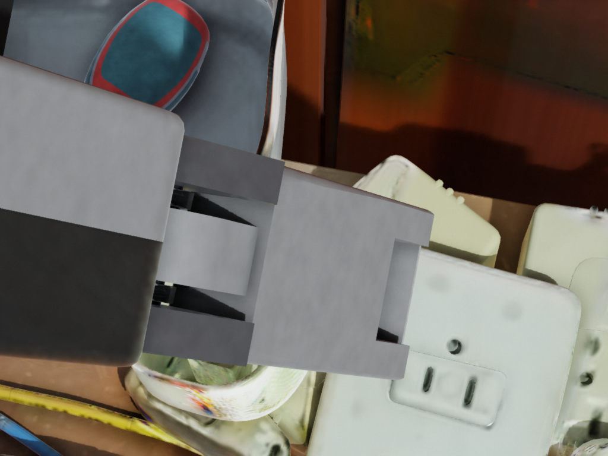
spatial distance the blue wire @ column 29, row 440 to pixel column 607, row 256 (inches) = 7.5
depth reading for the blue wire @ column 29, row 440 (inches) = 24.1
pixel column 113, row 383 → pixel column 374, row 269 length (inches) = 9.8
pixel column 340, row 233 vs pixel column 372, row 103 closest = pixel column 340, row 233
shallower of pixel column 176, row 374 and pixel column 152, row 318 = pixel column 152, row 318
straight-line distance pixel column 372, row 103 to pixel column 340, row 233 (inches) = 14.6
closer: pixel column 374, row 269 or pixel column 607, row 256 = pixel column 374, row 269
